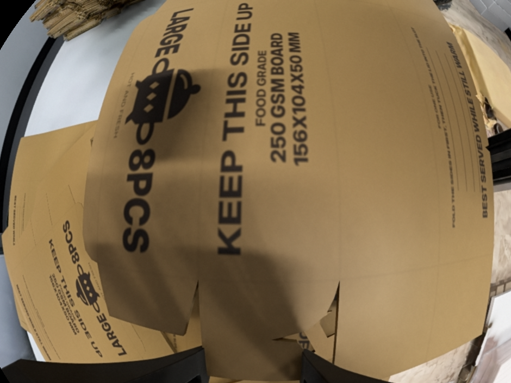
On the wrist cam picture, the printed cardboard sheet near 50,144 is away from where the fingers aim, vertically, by 148 millimeters up.
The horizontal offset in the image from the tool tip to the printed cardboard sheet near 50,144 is 262 millimeters left.
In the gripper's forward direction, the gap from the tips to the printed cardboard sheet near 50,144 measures 71 millimeters.
